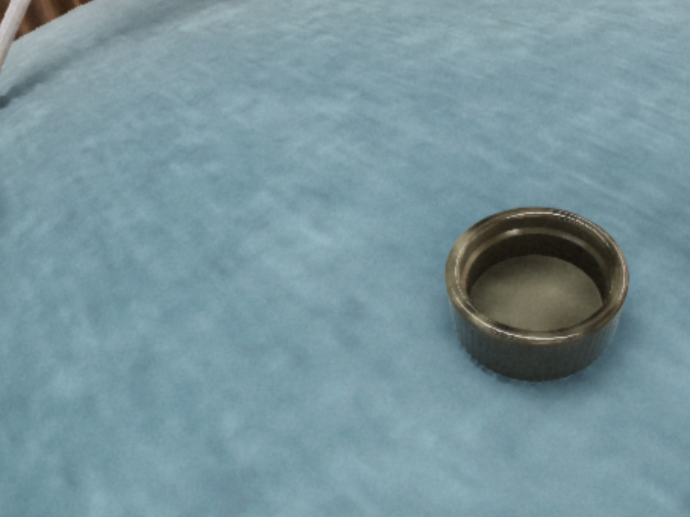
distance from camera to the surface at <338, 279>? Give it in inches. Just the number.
4.1
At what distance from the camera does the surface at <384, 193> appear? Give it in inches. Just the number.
4.7
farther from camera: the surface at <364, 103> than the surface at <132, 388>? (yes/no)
yes
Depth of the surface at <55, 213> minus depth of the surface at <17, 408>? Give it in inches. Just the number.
1.8
